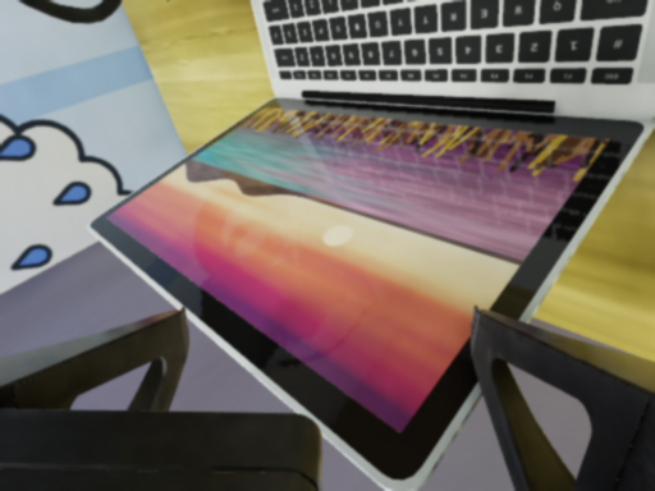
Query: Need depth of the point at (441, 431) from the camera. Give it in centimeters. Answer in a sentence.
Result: In this image, the depth of the point at (441, 431) is roughly 12 cm.
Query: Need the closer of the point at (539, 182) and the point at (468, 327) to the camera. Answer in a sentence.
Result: Comparing how far the point at (539, 182) and the point at (468, 327) are from the camera, the nearer is the point at (468, 327).
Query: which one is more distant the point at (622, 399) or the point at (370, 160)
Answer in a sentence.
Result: Of the point at (622, 399) and the point at (370, 160), the more distant from the viewpoint is the point at (370, 160).
